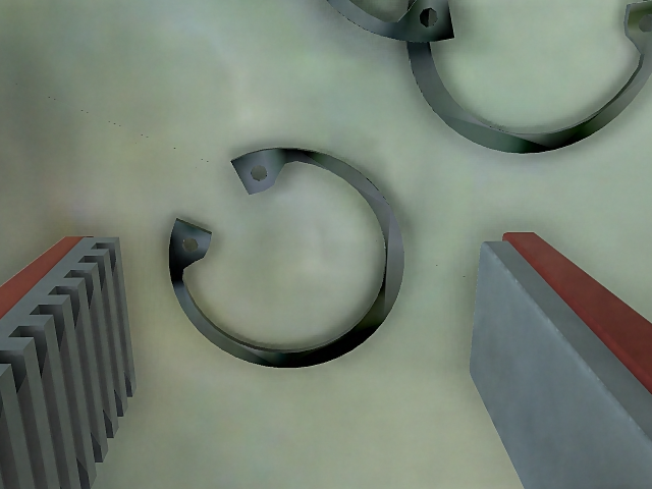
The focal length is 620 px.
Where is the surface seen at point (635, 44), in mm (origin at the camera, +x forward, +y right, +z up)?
(84, 42, 27)

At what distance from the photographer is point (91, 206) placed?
9.1 centimetres

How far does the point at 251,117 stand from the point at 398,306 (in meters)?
0.04

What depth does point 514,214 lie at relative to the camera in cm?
9.3

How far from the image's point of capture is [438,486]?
0.360 feet

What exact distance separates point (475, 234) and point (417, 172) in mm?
13

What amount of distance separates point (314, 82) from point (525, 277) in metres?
0.04

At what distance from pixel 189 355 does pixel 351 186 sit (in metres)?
0.04

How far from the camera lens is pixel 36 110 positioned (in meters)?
0.09

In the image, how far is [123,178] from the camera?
0.294ft

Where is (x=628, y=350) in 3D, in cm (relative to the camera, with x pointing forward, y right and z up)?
(4.7, 2.3, -0.8)

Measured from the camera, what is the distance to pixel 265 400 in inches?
4.05

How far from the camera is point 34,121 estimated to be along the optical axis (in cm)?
8.7

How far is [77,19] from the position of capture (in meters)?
0.08
